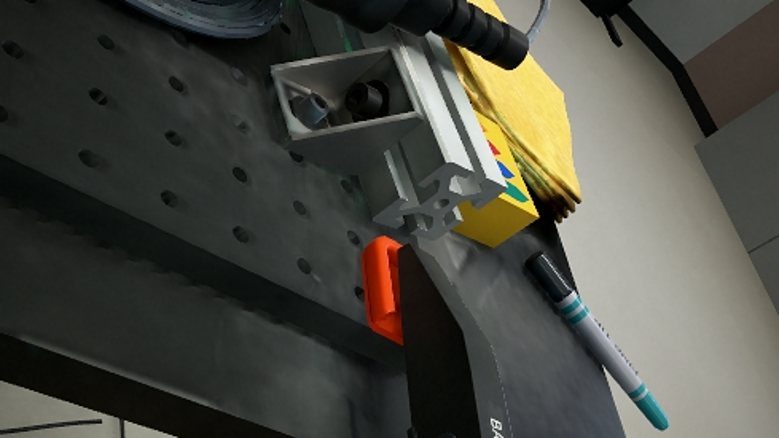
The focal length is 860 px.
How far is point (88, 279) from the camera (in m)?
0.224
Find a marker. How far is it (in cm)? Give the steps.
Location: (536, 262)
Edge pixels: (531, 254), (666, 428)
Span in pixels = √((666 − 531)² + (428 − 254)²) = 220 px
True span ≈ 11.5 cm
Depth = focal length × true span / span in pixels = 860 × 11.5 / 220 = 45.0 cm
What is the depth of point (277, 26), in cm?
35.5
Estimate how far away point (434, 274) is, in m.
0.290
